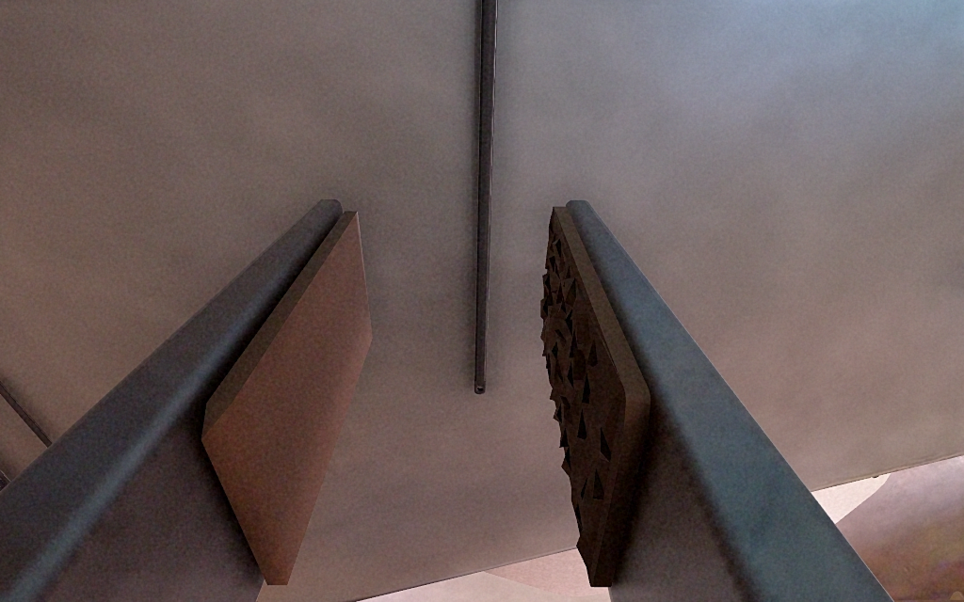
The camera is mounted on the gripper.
Before approaching the thin dark rod seen at column 481, row 281, how far must I move horizontally and vertically to be lined up?
Right: 0.5 cm, down: 1.3 cm

In the wrist camera, up or down from the end effector centerline, how far is the dark thin rod seen at column 5, row 391?
Down: 4.7 cm

How far should the hand move laterally to line up with the dark thin rod seen at column 5, row 391?
Left: 12.1 cm

Up or down, going by the wrist camera, to point the end effector at pixel column 168, row 30?
Up

Does the hand's line of travel pass pixel column 728, row 108 at a distance of 3 cm or less?
No

